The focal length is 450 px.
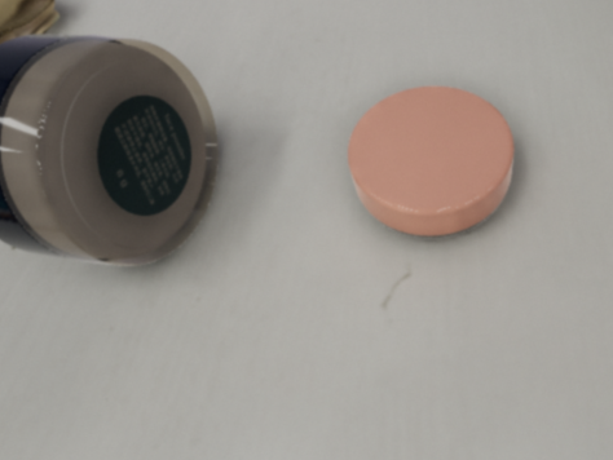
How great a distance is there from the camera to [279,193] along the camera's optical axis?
0.565 feet

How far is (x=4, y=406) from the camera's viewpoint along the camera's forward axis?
0.160 metres

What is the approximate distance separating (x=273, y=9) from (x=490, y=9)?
107mm

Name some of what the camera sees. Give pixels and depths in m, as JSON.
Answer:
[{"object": "round jar", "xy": [117, 195], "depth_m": 0.141}]

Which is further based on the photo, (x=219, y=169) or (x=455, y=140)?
(x=219, y=169)

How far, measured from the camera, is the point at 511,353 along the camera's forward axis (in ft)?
0.387

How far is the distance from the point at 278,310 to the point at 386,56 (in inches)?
4.74

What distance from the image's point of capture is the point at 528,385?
4.43 inches

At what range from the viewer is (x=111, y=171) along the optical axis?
0.139m

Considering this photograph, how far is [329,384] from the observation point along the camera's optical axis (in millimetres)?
132

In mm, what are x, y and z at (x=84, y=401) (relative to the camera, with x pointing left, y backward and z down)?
(57, -153, 48)

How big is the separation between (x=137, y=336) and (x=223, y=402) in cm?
3.7

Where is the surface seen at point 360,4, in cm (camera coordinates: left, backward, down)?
(-2.9, -21.9, -11.1)

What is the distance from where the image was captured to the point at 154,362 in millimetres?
153

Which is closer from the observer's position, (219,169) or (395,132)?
(395,132)

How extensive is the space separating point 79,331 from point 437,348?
110 mm

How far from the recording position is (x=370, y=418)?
0.123 meters
